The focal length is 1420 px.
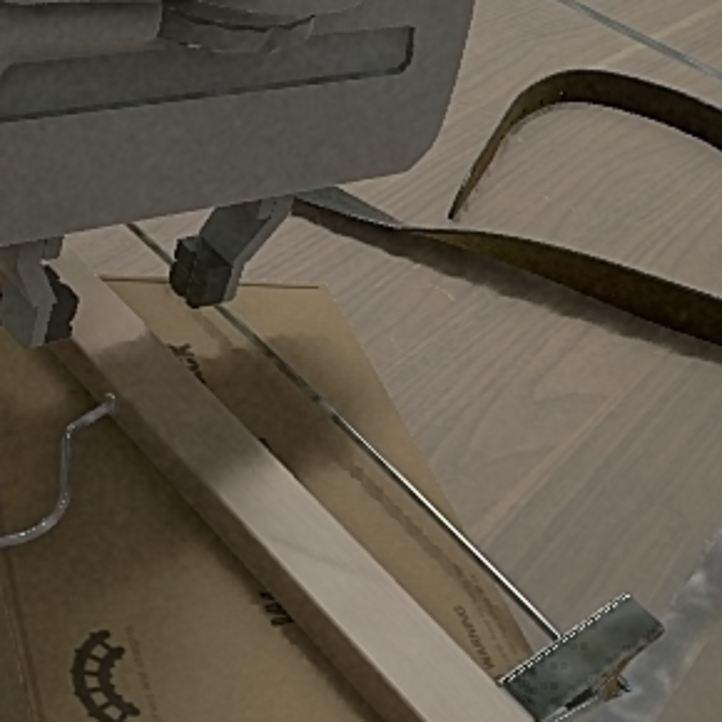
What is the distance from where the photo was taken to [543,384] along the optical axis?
0.645 m

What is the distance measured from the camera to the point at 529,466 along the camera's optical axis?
1.940 feet

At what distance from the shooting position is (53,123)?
346 mm

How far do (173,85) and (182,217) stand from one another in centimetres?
29.9

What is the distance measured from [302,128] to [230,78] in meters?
0.035

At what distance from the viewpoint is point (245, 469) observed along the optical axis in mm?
407

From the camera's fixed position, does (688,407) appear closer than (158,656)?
No

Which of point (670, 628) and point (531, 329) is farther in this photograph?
point (531, 329)

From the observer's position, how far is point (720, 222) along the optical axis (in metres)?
0.838

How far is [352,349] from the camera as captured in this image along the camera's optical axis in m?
0.497

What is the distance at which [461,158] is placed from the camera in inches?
31.75

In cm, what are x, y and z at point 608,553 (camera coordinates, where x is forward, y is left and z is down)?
(56.2, -9.5, 7.5)

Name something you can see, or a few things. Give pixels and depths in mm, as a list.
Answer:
- wooden hanger [128, 364]: 430 mm
- brown cardboard package [143, 643]: 359 mm

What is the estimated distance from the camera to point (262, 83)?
392 millimetres

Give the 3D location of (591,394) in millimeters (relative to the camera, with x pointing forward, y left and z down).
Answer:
(650, -102, 15)

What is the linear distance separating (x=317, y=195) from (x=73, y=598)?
1.226 ft

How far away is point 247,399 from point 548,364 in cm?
23.8

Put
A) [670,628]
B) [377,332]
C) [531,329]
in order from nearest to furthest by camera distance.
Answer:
[670,628], [377,332], [531,329]
